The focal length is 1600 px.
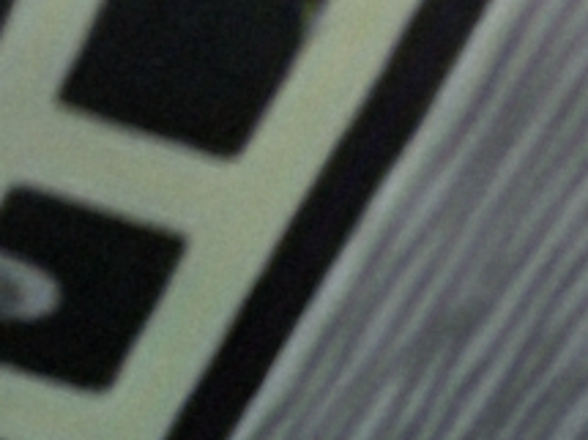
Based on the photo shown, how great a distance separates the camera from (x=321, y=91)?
4.55 inches

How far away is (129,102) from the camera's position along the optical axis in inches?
4.50

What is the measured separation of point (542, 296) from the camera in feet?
0.408

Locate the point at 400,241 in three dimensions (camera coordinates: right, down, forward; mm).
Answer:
(8, 2, 121)

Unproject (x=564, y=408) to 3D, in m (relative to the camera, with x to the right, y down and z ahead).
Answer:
(0.021, 0.015, 0.129)

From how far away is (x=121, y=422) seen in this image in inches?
4.92

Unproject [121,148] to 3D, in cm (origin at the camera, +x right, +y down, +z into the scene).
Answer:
(-1.2, -0.5, 11.6)

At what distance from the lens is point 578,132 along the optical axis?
0.119 m

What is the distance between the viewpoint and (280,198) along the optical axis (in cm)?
11.9

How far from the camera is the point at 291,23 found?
113 millimetres

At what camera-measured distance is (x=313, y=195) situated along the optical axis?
0.119 metres

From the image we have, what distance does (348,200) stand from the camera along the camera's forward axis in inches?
4.70
